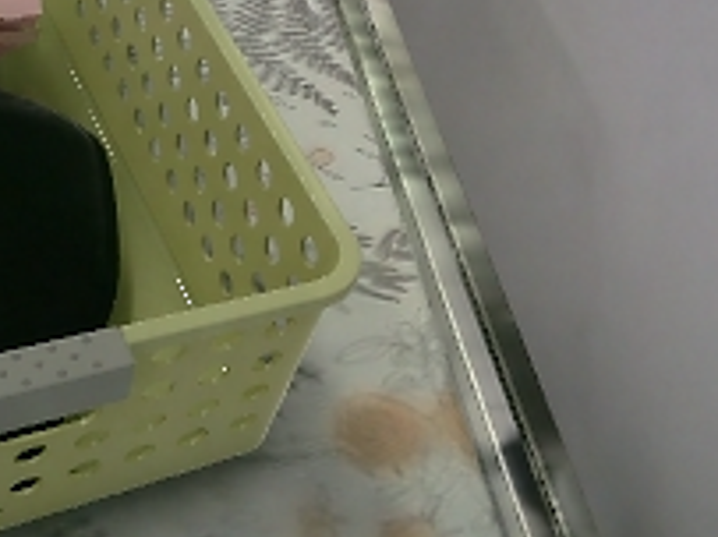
Please tell me whether the point at (546, 174) or the point at (97, 160) is farther from the camera. Answer: The point at (546, 174)
So how far is the point at (443, 521) from the point at (546, 174)? Answer: Approximately 15.9 cm
what is distance of the point at (443, 521) to the camera Answer: Approximately 35.5 cm
Give me the range from the camera to the point at (259, 245). Answer: Approximately 33.9 cm
What's the distance from my viewpoint to the point at (206, 524)? Answer: Approximately 33.6 cm
Kindly provide the distance between the point at (259, 245) and the point at (97, 160). Answer: Approximately 8.5 cm
Can you tell how far the point at (422, 408) is from the camera? Answer: Approximately 38.1 cm
For this image, determine the depth of the point at (341, 351). Answer: Approximately 38.8 cm
